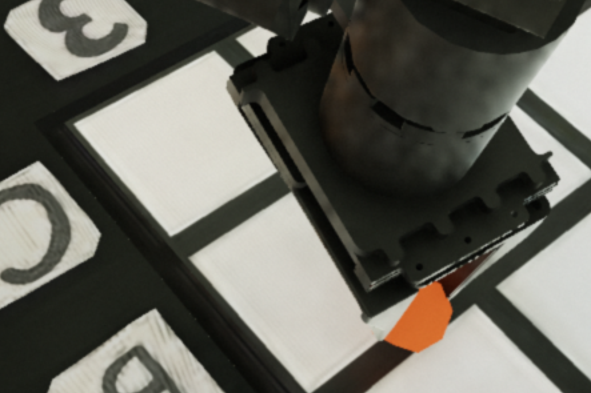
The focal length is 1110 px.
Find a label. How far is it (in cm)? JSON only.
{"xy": [68, 29], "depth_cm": 58.1}
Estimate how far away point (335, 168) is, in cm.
37.0
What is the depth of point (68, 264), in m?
0.490
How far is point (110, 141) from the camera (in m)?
0.538
